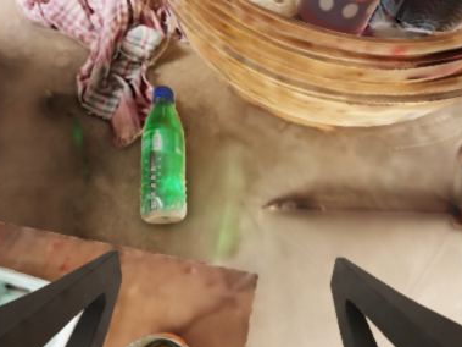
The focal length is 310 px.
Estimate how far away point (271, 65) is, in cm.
32.5
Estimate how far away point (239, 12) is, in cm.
28.4
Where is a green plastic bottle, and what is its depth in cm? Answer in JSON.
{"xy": [165, 155], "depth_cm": 36.0}
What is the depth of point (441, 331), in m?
0.065
